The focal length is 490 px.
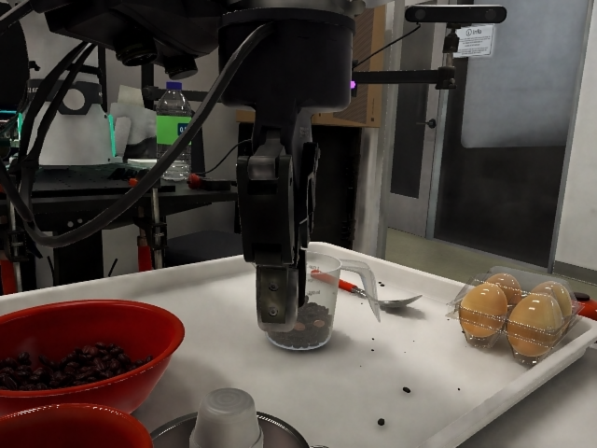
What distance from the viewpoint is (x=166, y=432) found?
28.9cm

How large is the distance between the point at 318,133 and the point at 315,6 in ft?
6.252

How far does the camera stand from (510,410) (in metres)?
0.405

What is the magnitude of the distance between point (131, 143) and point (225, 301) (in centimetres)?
66.5

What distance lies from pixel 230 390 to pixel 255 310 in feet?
1.048

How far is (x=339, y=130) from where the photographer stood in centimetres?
218.8

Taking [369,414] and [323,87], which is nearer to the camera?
[323,87]

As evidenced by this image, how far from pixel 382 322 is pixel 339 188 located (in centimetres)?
171.3

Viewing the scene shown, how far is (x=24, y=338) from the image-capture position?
408 mm

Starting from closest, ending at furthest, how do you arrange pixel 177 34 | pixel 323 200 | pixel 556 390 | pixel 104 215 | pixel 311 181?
pixel 104 215, pixel 177 34, pixel 311 181, pixel 556 390, pixel 323 200

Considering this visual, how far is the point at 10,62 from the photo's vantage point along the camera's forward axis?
1.191 meters

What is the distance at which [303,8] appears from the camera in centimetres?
24.1

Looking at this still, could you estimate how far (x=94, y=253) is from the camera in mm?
844

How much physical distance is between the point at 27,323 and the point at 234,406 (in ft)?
0.821

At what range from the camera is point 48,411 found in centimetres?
23.2

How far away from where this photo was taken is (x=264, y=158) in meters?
0.228

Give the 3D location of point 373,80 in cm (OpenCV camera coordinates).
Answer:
(15.6, -29.7, 102.1)

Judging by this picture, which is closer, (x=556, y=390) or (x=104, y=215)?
(x=104, y=215)

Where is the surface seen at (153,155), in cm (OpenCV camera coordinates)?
(-35.8, -16.9, 121.3)

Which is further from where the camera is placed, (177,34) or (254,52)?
(177,34)

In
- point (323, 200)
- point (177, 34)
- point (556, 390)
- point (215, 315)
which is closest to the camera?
point (177, 34)

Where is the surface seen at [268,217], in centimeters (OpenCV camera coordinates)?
(-1.5, -0.3, 23.8)

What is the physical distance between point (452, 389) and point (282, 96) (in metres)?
0.306
